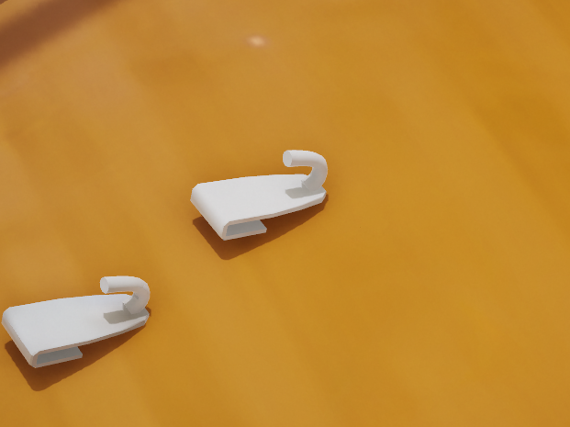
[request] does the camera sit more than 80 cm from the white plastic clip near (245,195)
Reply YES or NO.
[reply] NO.
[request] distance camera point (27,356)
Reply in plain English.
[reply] 50.6 cm.
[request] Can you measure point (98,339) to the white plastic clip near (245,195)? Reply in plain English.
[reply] ~6.0 cm
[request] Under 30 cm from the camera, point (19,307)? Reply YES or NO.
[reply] NO.
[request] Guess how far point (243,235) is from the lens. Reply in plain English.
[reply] Close to 54.3 cm.
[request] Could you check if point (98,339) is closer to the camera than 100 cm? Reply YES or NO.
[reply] YES.
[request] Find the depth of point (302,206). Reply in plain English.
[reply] About 55.0 cm.
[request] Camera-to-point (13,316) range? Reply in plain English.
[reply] Around 51.2 cm.
